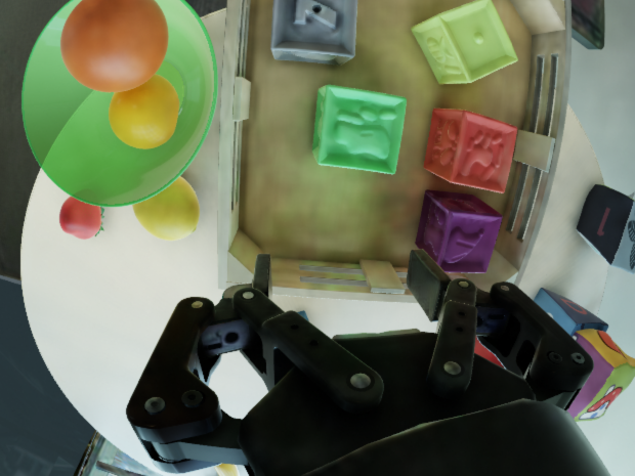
In which direction and by how much should the end effector translate sideways to align with the purple block at (448, 239)?
A: 10 cm right
B: 10 cm left
Answer: A: 10 cm right
In which direction and by how much should the end effector translate sideways to align with the gray block at (313, 37)? Answer in centimetres. Round it.
Answer: 1 cm left
In which direction and by how much should the end effector translate sideways to align with the orange at (112, 45)?
A: 12 cm left
B: 12 cm right
Answer: A: 12 cm left
In which direction and by how much should the end effector translate sideways to align with the yellow orange fruit at (133, 123)?
A: 14 cm right
B: 14 cm left
Answer: B: 14 cm left
In which direction and by how much should the end effector translate sideways to align with the surface at (565, 309)?
A: 30 cm right
B: 30 cm left
Answer: A: 30 cm right
